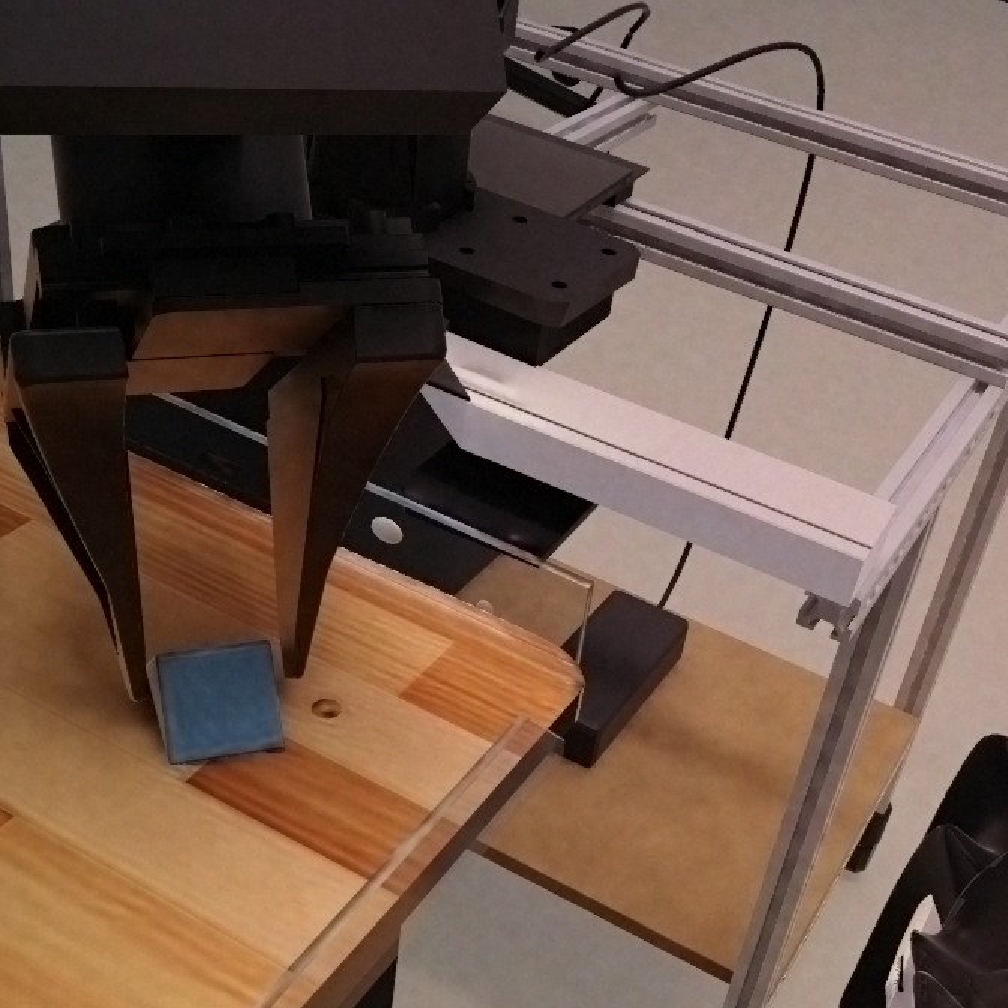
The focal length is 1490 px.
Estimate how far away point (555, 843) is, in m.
0.875
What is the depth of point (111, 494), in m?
0.332
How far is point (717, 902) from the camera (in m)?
0.857
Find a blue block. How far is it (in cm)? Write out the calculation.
Location: (215, 720)
Edges: (156, 710), (277, 693)
Apparent size = sqrt((277 - 156)^2 + (710 - 693)^2) = 122 px
Actual size ≈ 3.1 cm
Depth = focal length * actual size / apparent size = 1490 * 3.1 / 122 = 37.9 cm
